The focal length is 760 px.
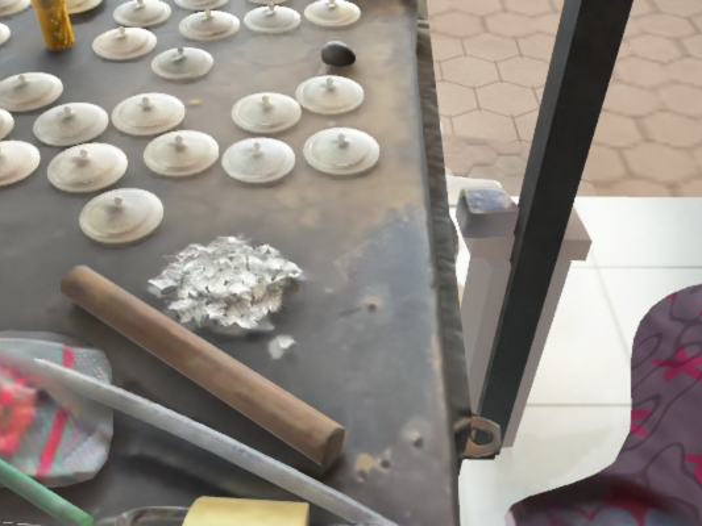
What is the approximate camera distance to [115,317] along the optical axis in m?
0.21

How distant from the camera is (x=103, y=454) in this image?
0.19m

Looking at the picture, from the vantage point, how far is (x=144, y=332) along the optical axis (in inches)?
8.29

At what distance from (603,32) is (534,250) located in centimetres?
25.1

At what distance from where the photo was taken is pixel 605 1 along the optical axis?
24.21 inches

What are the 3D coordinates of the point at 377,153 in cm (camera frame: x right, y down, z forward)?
(1.0, -4.2, 28.7)

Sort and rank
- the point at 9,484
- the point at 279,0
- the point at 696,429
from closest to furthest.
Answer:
the point at 9,484 → the point at 279,0 → the point at 696,429

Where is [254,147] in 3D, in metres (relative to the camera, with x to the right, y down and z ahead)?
(-0.035, -0.042, 0.278)

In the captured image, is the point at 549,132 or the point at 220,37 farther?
the point at 549,132

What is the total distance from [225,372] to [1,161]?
0.14 metres

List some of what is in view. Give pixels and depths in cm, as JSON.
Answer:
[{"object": "white lid", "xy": [19, 165], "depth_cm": 27.4}, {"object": "brown wooden stick", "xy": [135, 321], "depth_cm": 21.2}]

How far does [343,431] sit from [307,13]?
241 millimetres

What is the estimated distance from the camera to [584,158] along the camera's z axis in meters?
0.72

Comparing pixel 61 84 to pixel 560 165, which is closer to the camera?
pixel 61 84

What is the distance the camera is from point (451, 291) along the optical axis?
0.27 metres

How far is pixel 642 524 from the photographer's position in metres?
0.53

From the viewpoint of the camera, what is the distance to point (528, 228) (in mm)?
786

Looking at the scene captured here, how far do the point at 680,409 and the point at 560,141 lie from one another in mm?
260
